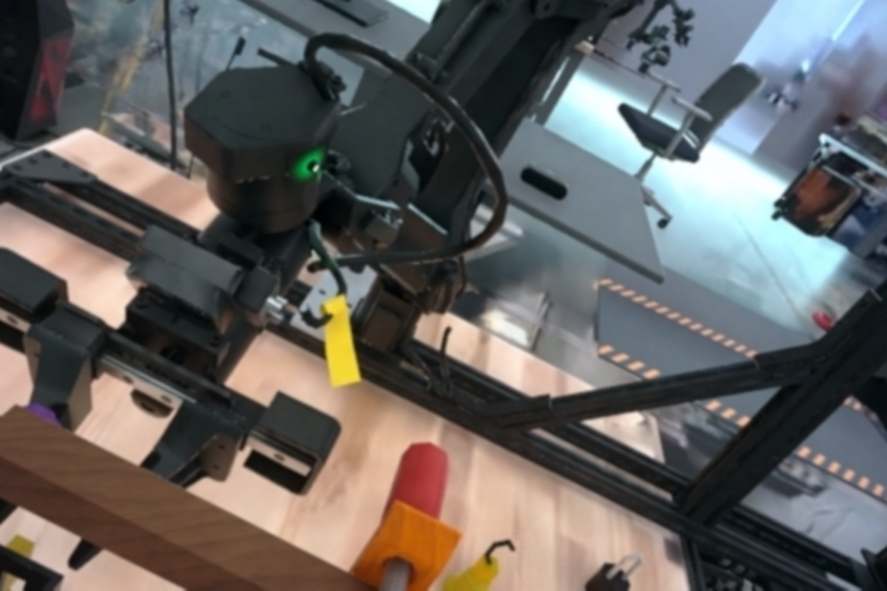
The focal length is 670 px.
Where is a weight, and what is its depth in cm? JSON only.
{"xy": [606, 576], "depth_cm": 54.4}
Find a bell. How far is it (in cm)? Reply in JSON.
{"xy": [458, 582], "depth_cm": 49.0}
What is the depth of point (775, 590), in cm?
67.6
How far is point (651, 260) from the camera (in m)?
1.277
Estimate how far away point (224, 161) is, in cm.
29.4
